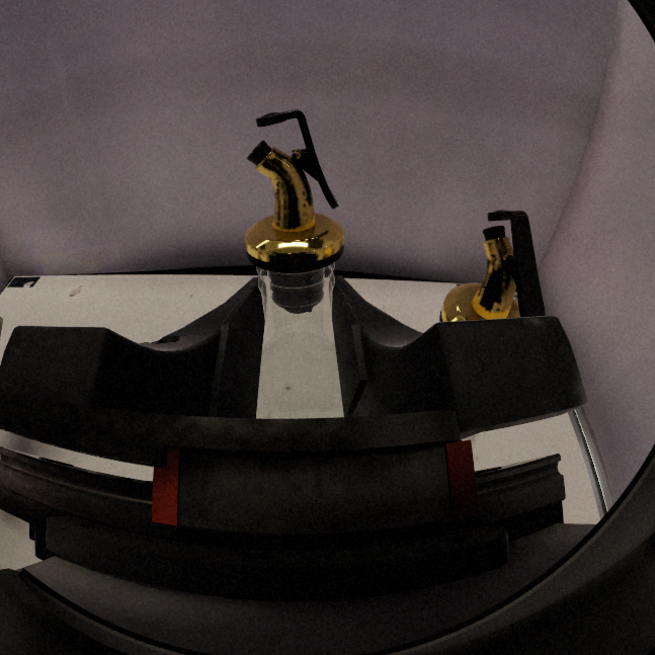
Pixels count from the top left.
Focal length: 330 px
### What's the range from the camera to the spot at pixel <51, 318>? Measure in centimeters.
~46.1 cm

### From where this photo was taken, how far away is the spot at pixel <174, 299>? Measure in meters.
~0.506 m

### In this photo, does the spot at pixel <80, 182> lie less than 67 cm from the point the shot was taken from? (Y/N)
Y

